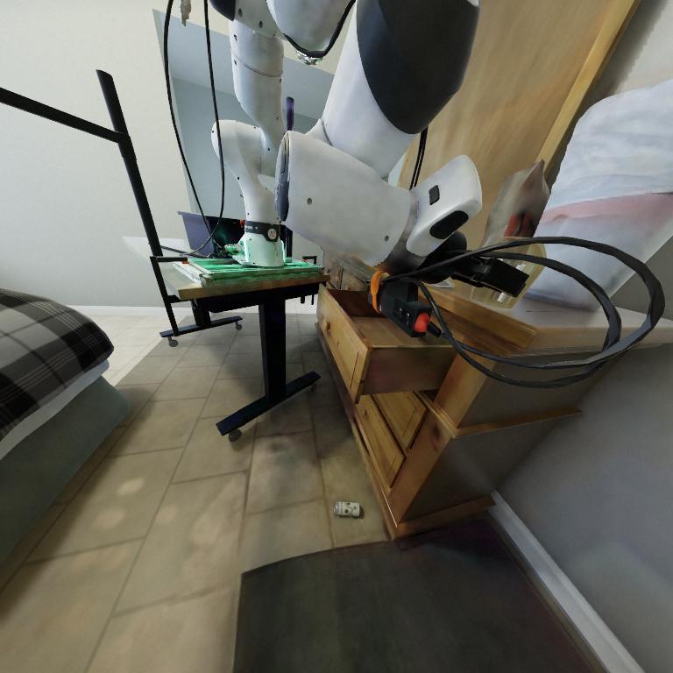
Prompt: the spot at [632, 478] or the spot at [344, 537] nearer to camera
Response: spot at [632, 478]

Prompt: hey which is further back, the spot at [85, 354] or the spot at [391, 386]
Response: spot at [85, 354]

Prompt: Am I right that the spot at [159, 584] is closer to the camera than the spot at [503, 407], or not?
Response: No

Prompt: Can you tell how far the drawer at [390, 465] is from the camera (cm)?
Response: 69.9

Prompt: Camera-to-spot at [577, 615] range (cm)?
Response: 57.9

